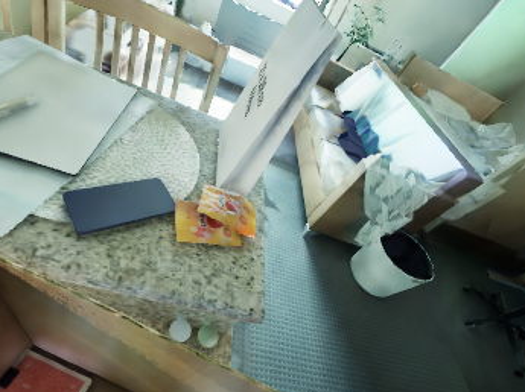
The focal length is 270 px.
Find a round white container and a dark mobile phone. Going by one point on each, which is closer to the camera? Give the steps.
Round white container: at (399, 271), depth ≈ 162.5 cm
Dark mobile phone: at (87, 202), depth ≈ 38.5 cm
Comparison: 38.5 < 162.5
Closer: dark mobile phone
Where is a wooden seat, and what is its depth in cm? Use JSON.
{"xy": [186, 40], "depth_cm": 76.9}
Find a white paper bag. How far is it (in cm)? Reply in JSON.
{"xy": [239, 173], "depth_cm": 50.3}
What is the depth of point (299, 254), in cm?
187.6
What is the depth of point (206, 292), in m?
0.38
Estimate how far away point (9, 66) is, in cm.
51.1
